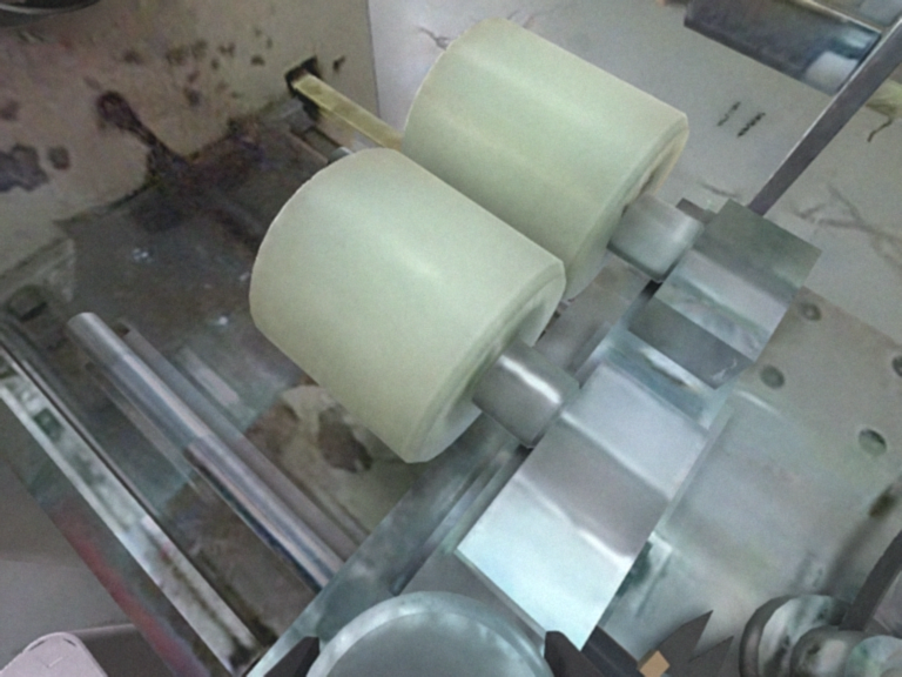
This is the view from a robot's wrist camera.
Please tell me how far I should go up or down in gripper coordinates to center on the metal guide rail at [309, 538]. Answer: Down 8.4cm.
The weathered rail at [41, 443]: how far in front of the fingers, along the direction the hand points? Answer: 23.0cm.
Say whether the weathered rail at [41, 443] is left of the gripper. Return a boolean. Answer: True
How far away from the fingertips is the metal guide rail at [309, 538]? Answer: 20.2cm.
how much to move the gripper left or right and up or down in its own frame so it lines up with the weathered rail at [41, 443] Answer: Left 27.0cm, then down 5.3cm.
